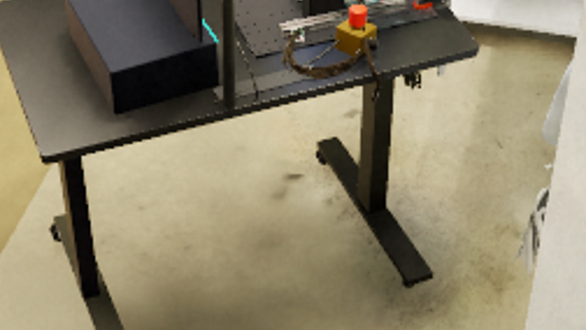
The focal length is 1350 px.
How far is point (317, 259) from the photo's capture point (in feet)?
12.372

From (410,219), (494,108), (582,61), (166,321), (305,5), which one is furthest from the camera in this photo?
(494,108)

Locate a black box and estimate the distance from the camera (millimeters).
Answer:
(115, 29), 2998 millimeters

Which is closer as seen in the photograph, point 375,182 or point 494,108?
point 375,182

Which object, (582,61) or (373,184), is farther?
(373,184)

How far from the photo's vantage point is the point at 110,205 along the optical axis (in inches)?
154.31

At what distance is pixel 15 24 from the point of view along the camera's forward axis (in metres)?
3.208

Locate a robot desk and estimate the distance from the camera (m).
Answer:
[45,59], 3.109 m

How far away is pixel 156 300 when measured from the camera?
3.652 meters

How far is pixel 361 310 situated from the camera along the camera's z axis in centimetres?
363.5

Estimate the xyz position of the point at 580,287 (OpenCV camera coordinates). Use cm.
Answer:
(50.8, 21.7, 245.0)

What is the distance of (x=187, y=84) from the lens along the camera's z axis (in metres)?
2.998

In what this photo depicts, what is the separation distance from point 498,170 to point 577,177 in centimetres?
138.0

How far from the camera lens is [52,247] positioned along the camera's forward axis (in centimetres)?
379.3

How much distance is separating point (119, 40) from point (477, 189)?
4.622ft

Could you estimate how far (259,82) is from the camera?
304.3cm

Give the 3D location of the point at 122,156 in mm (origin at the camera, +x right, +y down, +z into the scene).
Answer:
(-518, -25, 4075)

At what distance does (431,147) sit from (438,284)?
1.824 ft

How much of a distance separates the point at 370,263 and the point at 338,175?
11.76 inches
